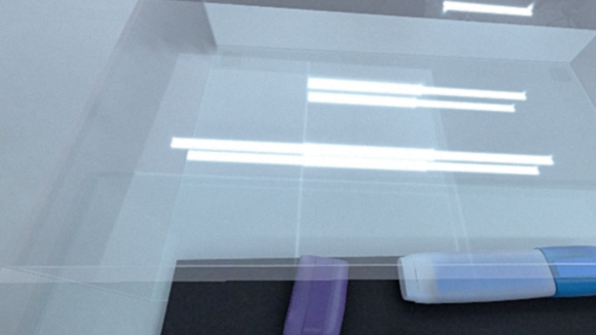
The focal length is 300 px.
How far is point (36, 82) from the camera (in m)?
0.225
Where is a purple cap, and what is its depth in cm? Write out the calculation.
Pixel: (318, 328)
Endpoints: (289, 306), (343, 315)
Span in the image = √((343 - 289)² + (315 - 306)²) = 55 px
Actual span ≈ 2.6 cm
Distance = focal length × actual span / span in the image = 300 × 2.6 / 55 = 14.2 cm
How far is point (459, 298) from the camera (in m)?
0.152
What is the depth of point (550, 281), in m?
0.157
